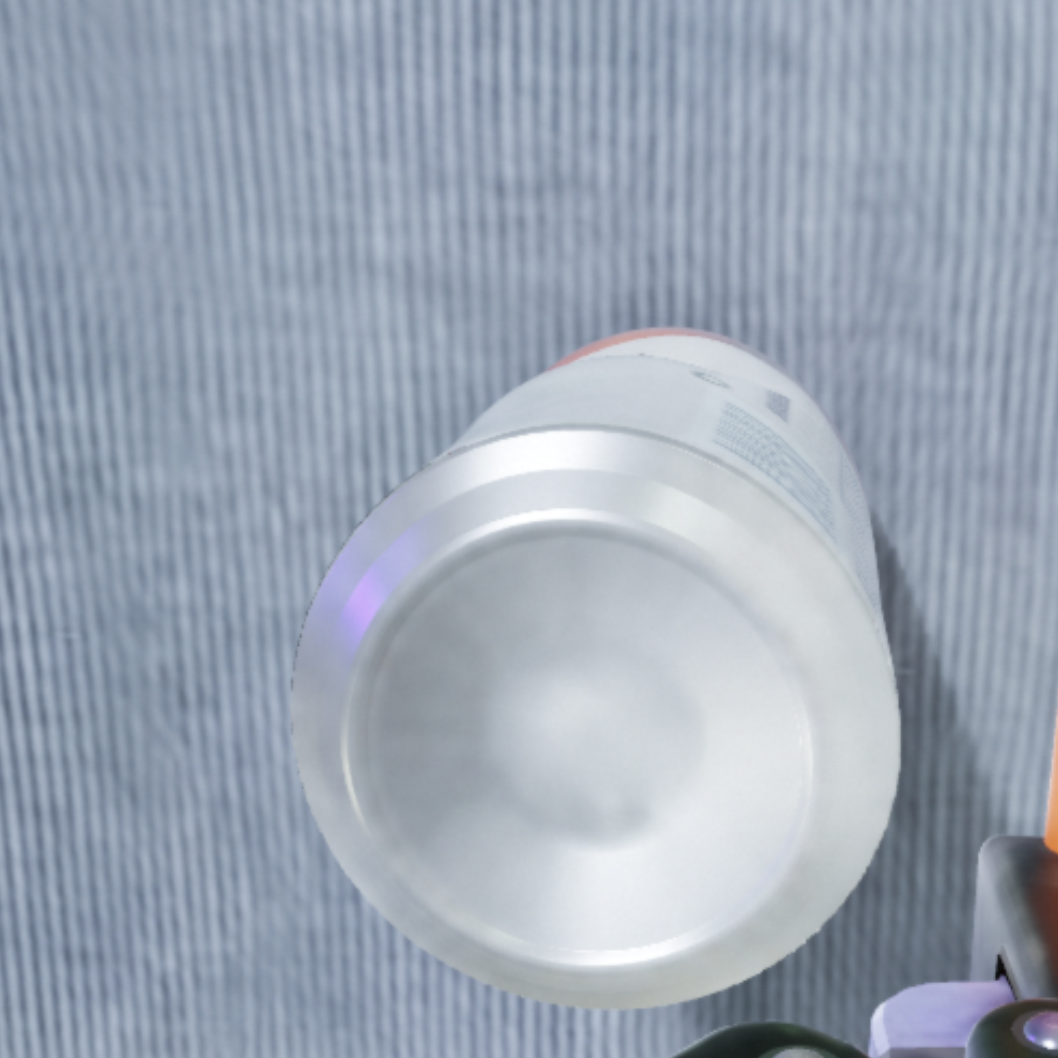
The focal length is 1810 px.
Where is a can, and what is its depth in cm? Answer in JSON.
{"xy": [649, 559], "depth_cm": 18.5}
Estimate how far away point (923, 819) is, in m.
0.323
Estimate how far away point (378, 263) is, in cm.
29.4
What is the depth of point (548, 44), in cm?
28.4
